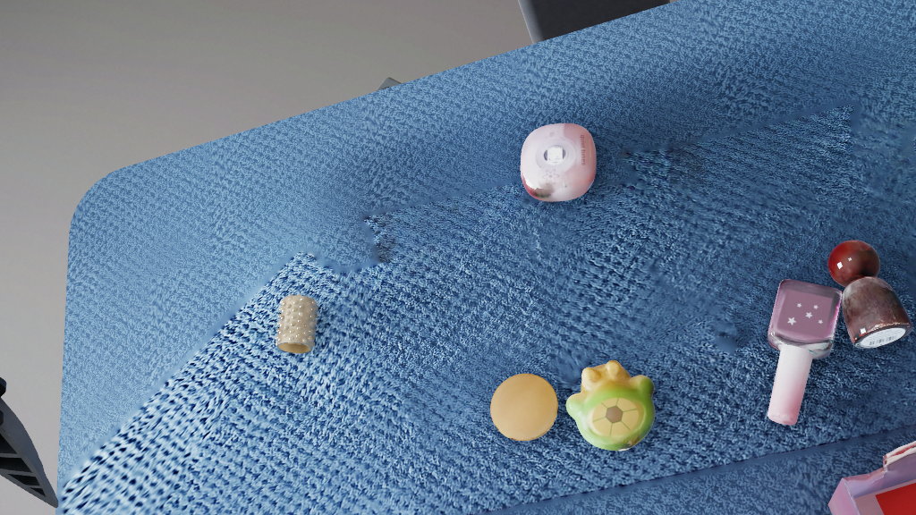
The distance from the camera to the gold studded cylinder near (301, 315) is 0.60 meters.
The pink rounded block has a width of 0.05 meters.
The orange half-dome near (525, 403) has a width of 0.04 meters.
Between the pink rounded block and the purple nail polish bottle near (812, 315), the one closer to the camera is the purple nail polish bottle.
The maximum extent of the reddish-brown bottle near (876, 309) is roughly 0.06 meters.
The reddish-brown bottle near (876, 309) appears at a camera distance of 0.49 meters.
